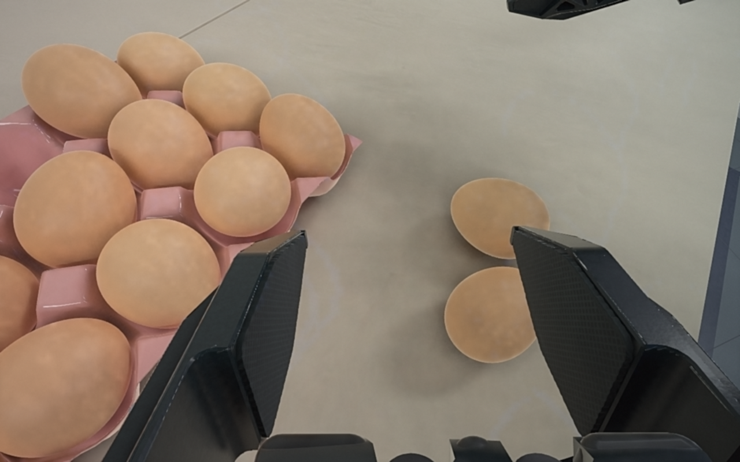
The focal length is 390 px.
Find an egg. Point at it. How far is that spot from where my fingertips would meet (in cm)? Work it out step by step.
Where the fingertips would meet: at (408, 234), depth ≈ 11.0 cm
Egg: at (495, 201), depth ≈ 19.9 cm
Ahead = object depth − fingertip depth = 19.9 − 11.0 = 8.9 cm
Right of the fingertips ≈ 5.3 cm
Down from the fingertips ≈ -1.6 cm
Straight-line distance = √(ahead² + right² + down²) = √(8.9² + 5.3² + (-1.6)²) = 10.5 cm
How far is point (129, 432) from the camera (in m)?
0.055
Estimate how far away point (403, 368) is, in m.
0.190
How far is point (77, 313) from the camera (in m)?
0.146
